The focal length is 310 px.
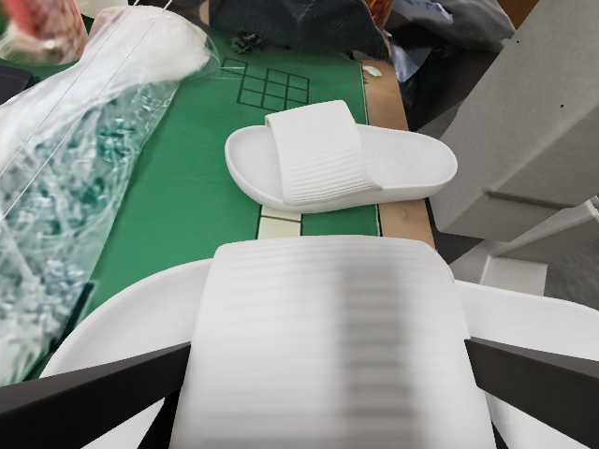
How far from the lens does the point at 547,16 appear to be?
35.5 cm

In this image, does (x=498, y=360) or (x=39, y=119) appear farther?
(x=39, y=119)

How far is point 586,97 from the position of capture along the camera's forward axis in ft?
0.98

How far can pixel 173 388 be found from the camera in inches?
3.07

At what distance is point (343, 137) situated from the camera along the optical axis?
27.3 centimetres

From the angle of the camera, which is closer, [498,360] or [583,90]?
[498,360]

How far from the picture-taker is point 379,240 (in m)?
0.11

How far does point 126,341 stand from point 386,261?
0.309 feet

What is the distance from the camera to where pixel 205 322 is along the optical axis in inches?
3.57

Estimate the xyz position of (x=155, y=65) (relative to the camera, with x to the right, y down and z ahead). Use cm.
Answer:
(-15.2, -17.1, 34.6)

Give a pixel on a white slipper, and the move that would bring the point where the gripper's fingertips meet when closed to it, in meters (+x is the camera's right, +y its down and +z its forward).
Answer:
[318, 161], offset (0.011, -0.096, 0.174)

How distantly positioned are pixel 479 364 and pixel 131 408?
0.07 m

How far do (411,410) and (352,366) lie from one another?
0.051ft

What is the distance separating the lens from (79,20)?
1.144ft

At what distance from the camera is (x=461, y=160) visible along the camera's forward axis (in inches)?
18.85

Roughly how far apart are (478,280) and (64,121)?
2.469 feet

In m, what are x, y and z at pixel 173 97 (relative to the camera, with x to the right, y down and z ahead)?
(-0.139, -0.143, 0.360)

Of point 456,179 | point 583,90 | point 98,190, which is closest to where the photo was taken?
point 98,190
